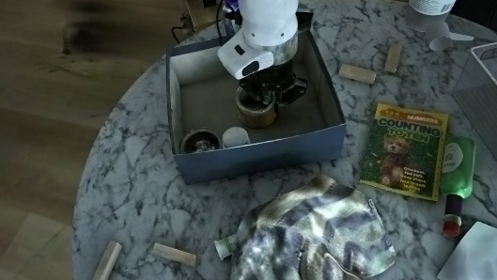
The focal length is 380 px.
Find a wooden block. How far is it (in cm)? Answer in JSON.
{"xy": [103, 276], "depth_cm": 65.5}
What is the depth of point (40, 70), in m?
2.115
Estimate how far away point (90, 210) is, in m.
0.751
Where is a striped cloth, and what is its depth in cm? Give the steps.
Position in the image: (315, 252)
Endpoints: (231, 260), (394, 260)
Apparent size = 394 - 231 = 163 px
True size ~ 26.7 cm
Depth = focal length * true size / apparent size = 380 * 26.7 / 163 = 62.2 cm
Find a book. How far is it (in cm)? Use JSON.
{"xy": [396, 140], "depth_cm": 74.2}
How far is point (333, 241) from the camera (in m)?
0.621
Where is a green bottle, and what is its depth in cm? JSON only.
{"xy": [461, 178], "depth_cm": 63.9}
